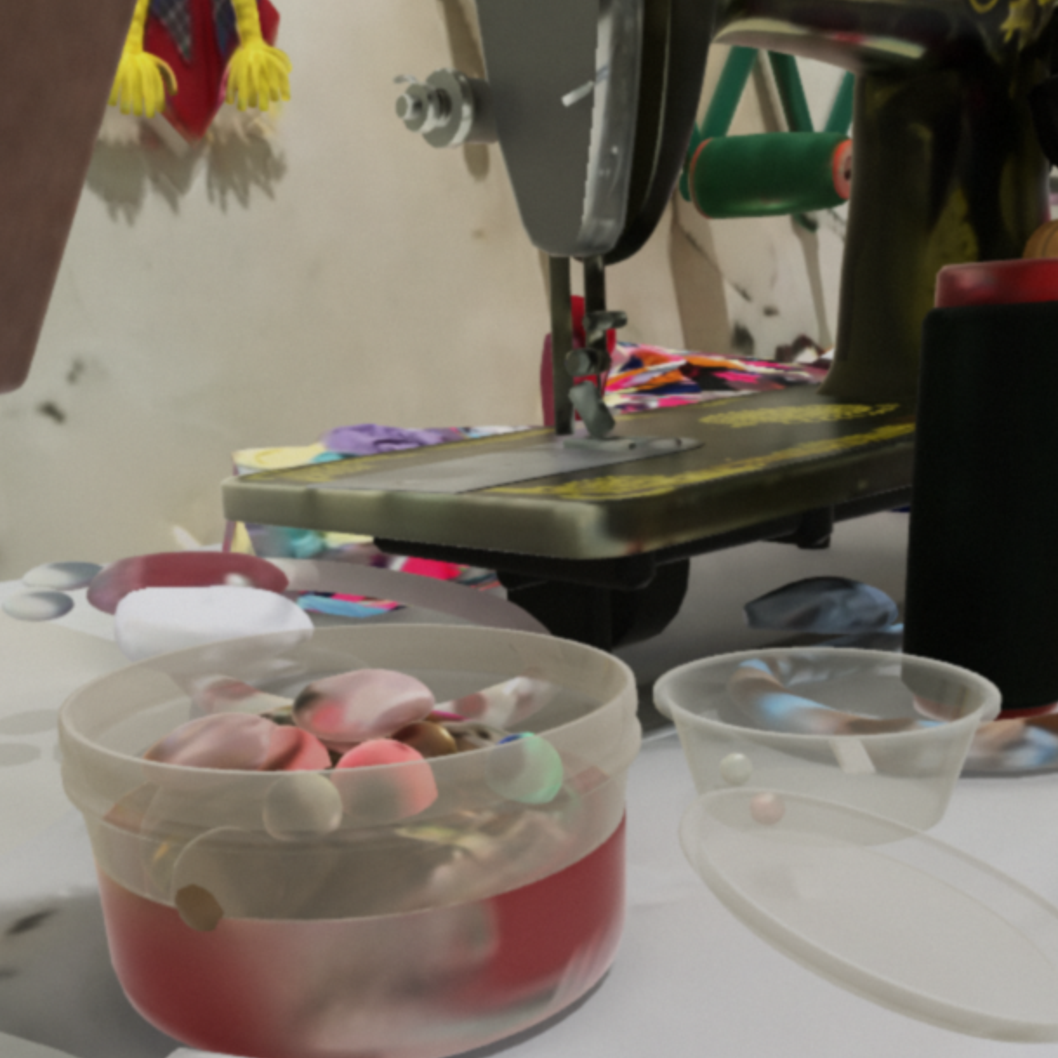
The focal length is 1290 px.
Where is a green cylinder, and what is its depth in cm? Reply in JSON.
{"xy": [789, 179], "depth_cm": 88.5}
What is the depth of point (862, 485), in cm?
36.5
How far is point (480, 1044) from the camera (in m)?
0.202
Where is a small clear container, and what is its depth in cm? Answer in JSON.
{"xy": [787, 767], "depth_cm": 26.3}
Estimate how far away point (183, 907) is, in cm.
19.9
